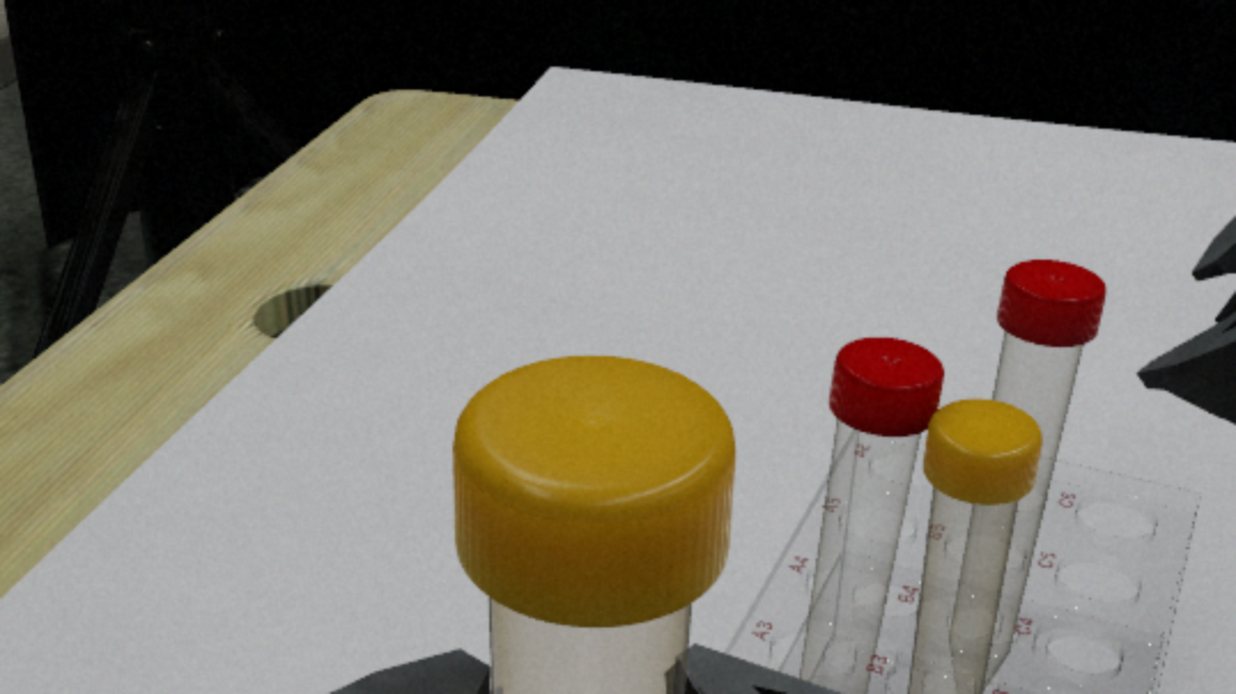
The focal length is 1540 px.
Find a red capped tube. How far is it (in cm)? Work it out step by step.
Location: (885, 481)
Endpoints: (825, 509), (902, 524)
Span in pixels = √((902 - 825)² + (524 - 509)²) = 78 px
True span ≈ 1.6 cm
Depth = focal length · true span / span in pixels = 1540 · 1.6 / 78 = 31.6 cm
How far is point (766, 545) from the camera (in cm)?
45.4
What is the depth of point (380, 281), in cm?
60.0
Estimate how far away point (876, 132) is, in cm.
72.2
